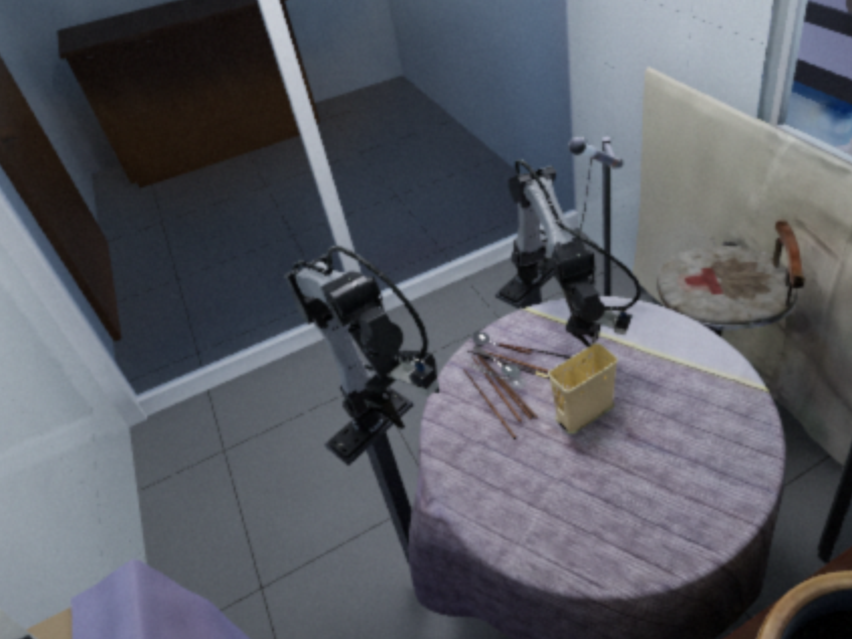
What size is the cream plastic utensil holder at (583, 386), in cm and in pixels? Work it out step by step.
Real span: about 16.4 cm
Opposite edges: (554, 406), (616, 369)
Span in the image = sqrt((616 - 554)^2 + (406 - 369)^2) = 72 px
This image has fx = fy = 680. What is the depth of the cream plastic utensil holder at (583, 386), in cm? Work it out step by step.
Distance from the camera = focal length * real span / span in the image = 680 * 16.4 / 72 = 154.9 cm
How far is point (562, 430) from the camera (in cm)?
156.3
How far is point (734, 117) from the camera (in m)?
2.127
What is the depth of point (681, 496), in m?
1.404
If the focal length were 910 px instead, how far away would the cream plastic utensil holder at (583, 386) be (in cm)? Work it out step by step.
Distance from the camera = focal length * real span / span in the image = 910 * 16.4 / 72 = 207.3 cm
